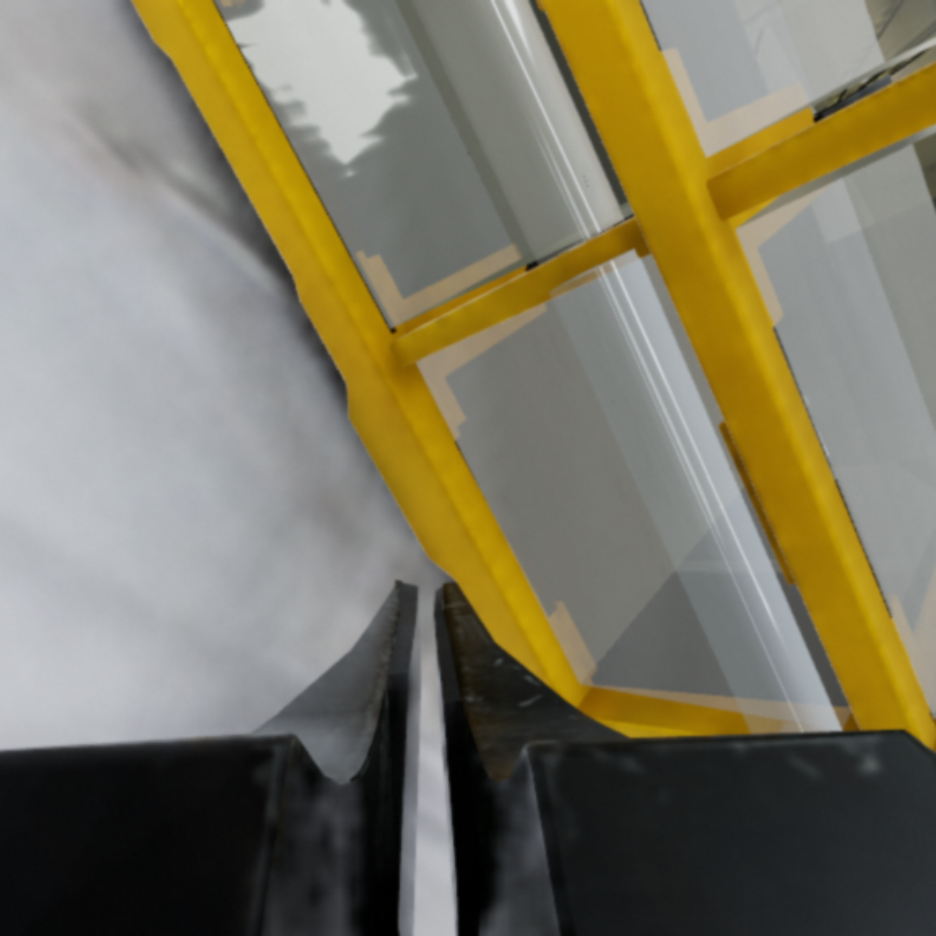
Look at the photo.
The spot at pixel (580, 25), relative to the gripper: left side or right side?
right
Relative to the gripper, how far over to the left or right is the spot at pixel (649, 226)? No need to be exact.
0.04 m to the right
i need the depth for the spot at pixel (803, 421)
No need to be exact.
about 0.13 m
